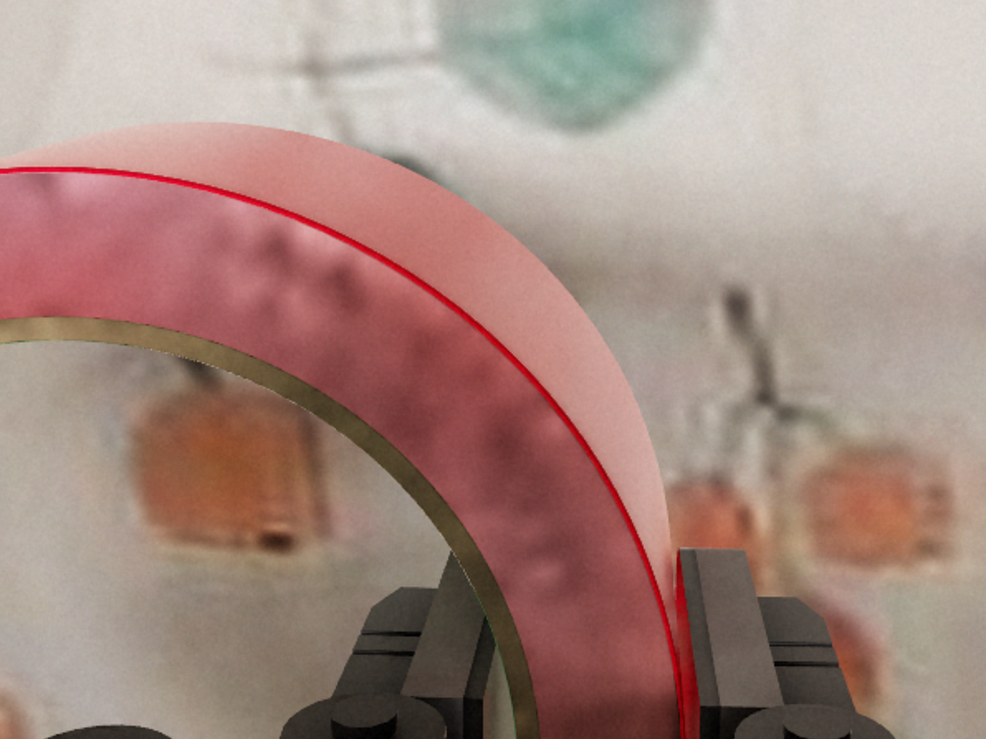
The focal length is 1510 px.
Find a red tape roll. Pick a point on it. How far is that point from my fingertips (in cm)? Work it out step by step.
Where the fingertips would meet: pixel (597, 664), depth ≈ 14.9 cm
Red tape roll: pixel (460, 402), depth ≈ 12.2 cm
Forward = object depth - fingertip depth = 12.2 - 14.9 = -2.7 cm
Right of the fingertips ≈ -1.1 cm
Down from the fingertips ≈ -2.9 cm
Total distance = √(forward² + right² + down²) = √((-2.7)² + (-1.1)² + (-2.9)²) = 4.1 cm
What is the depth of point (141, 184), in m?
0.12
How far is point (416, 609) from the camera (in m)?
0.14
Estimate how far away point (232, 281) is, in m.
0.12
